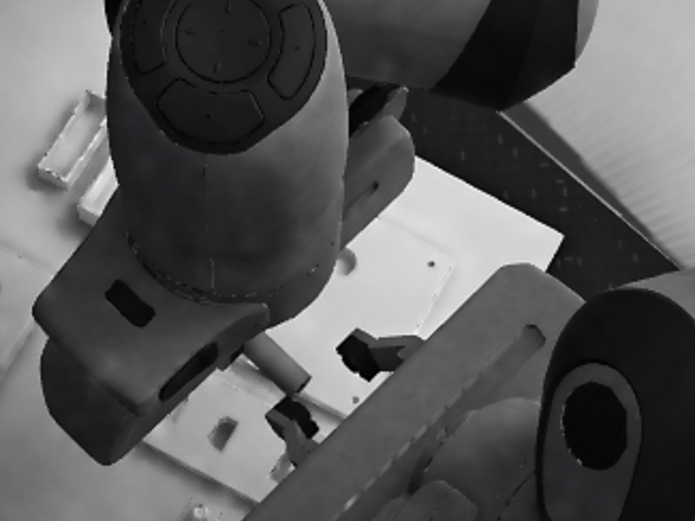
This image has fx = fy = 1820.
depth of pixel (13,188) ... 1030 mm
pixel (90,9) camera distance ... 1070 mm
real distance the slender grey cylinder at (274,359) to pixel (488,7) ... 264 mm
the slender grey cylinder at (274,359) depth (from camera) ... 880 mm
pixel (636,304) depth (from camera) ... 649 mm
